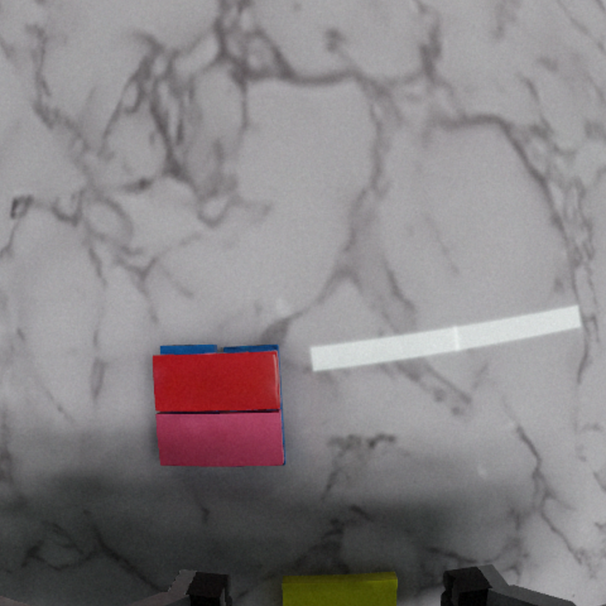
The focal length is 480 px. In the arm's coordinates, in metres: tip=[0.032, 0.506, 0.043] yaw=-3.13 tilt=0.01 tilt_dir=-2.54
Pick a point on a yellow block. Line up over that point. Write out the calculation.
Yellow block: at (375, 600)
Going straight down, the gripper lands at: (332, 542)
Error right in the image ≈ 0.016 m
Error up in the image ≈ -0.024 m
Image right, in the arm's axes = (cos(yaw), sin(yaw)) = (cos(-3.13), sin(-3.13)) = (-1.000, -0.012)
Image up, in the arm's axes = (-sin(yaw), cos(yaw)) = (0.012, -1.000)
Move = error right × image right + error up × image up = 0.016 × (-1.000, -0.012) + (-0.024) × (0.012, -1.000) = (-0.016, 0.024) m
Goal = tip + move = (0.032, 0.506) + (-0.016, 0.024) = (0.016, 0.530) m
Length of the move = √((-0.016)² + 0.024²) = 0.029 m
Lined up before the move (within 0.02 m)? 0.029 ≥ 0.02, so no
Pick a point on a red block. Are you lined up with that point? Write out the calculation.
Red block: at (250, 388)
Going straight down, the gripper lands at: (332, 542)
Error right in the image ≈ -0.028 m
Error up in the image ≈ 0.061 m
Image right, in the arm's axes = (cos(yaw), sin(yaw)) = (cos(-3.13), sin(-3.13)) = (-1.000, -0.012)
Image up, in the arm's axes = (-sin(yaw), cos(yaw)) = (0.012, -1.000)
Move = error right × image right + error up × image up = -0.028 × (-1.000, -0.012) + 0.061 × (0.012, -1.000) = (0.029, -0.061) m
Goal = tip + move = (0.032, 0.506) + (0.029, -0.061) = (0.061, 0.445) m
Length of the move = √(0.029² + (-0.061)²) = 0.068 m
Lined up (within 0.02 m)? 0.068 ≥ 0.02, so no
